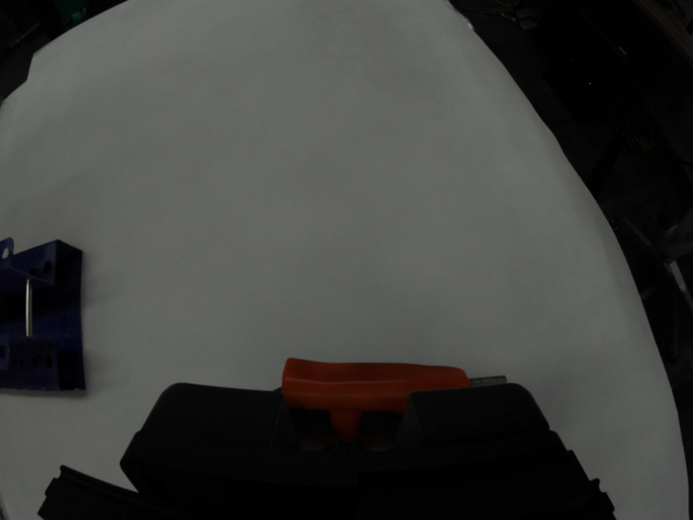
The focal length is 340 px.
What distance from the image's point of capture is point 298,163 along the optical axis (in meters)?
0.25

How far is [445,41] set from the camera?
266 mm

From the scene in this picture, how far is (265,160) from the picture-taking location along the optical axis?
25.4 cm

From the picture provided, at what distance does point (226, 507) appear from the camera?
0.03 metres

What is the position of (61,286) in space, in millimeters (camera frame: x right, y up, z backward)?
(-258, -25, -231)

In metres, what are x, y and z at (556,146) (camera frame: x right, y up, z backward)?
(0.165, 0.089, -0.221)

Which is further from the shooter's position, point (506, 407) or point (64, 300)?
point (64, 300)

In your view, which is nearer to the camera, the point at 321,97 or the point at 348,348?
the point at 348,348

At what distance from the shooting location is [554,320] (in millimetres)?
193

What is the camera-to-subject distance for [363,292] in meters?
0.23

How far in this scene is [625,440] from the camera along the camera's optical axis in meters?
0.15

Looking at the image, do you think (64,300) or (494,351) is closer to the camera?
(494,351)

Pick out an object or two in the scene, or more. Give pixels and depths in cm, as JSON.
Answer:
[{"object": "blue holder", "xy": [34, 305], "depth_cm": 22.7}]

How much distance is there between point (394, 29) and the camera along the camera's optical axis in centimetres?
28.5

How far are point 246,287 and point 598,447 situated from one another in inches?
10.60

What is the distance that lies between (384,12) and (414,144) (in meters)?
0.18

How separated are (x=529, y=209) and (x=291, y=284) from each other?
0.17 metres

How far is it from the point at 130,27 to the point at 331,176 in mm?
401
